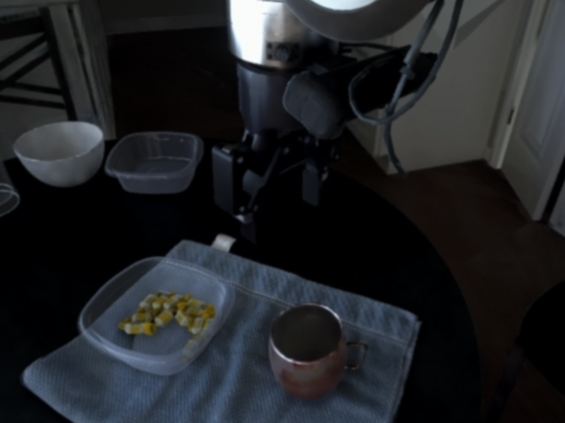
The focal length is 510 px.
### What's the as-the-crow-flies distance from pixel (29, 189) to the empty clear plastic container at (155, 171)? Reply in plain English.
Going straight from pixel (29, 189) to the empty clear plastic container at (155, 171) covers 0.235 meters.

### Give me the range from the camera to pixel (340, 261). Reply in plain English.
Pixel (340, 261) lies at roughly 0.824 meters from the camera.

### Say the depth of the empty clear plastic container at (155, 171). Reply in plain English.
Relative to the camera, the empty clear plastic container at (155, 171) sits at a depth of 1.056 meters.

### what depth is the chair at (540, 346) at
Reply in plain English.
The chair at (540, 346) lies at roughly 1.038 meters from the camera.

